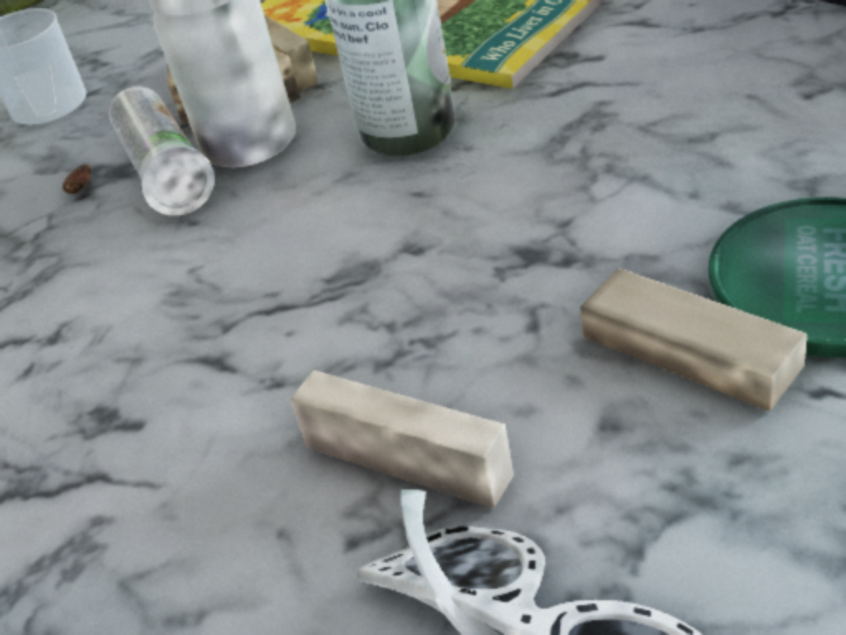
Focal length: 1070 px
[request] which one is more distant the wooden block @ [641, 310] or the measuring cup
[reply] The measuring cup.
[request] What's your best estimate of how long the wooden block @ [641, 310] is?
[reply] ~0.075 meters.
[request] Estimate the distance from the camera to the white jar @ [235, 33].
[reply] ~0.485 meters.
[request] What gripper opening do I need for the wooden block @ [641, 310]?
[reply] ~0.028 meters.
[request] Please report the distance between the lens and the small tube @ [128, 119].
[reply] ~0.528 meters.
